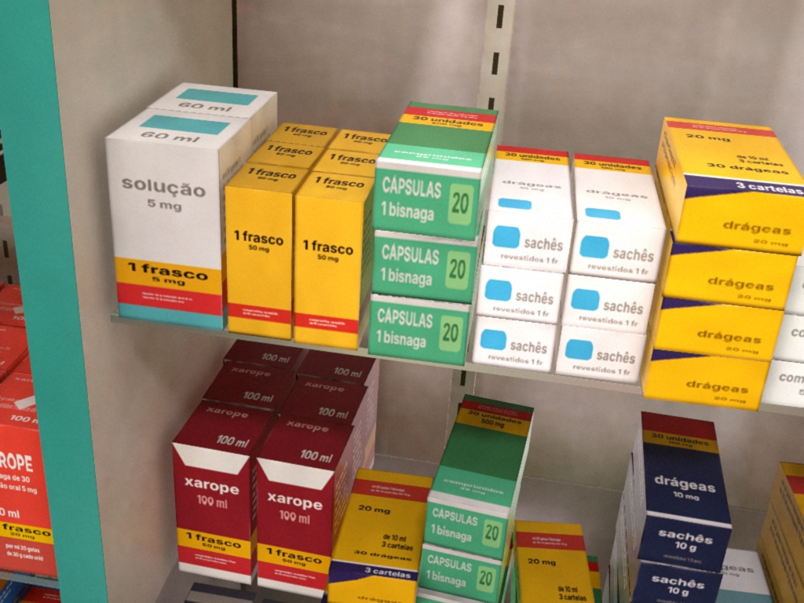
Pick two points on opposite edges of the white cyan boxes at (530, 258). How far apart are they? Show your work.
Actual span: about 4.3 cm
Edges: (482, 252), (566, 263)
Apparent span = sqrt((566 - 482)^2 + (263 - 252)^2) = 85 px
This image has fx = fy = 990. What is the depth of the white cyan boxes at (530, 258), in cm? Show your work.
Distance = focal length * actual span / apparent span = 990 * 4.3 / 85 = 50.1 cm
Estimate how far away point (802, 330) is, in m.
0.504
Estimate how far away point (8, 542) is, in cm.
64.4
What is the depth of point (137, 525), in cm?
65.9
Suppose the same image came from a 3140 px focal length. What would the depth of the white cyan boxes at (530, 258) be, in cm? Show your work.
Distance = focal length * actual span / apparent span = 3140 * 4.3 / 85 = 158.8 cm
